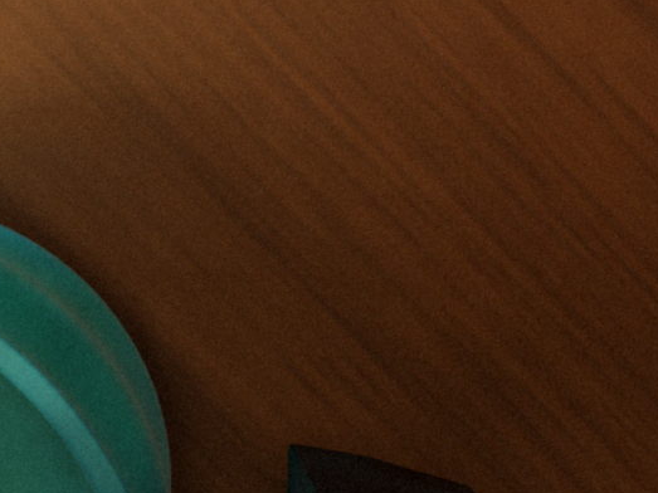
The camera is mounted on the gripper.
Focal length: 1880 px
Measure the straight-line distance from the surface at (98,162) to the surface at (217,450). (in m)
approximately 0.028 m
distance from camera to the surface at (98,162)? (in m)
approximately 0.163 m
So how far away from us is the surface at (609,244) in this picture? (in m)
approximately 0.161 m
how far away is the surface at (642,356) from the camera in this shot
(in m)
approximately 0.164 m
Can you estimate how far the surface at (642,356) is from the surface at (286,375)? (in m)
approximately 0.031 m
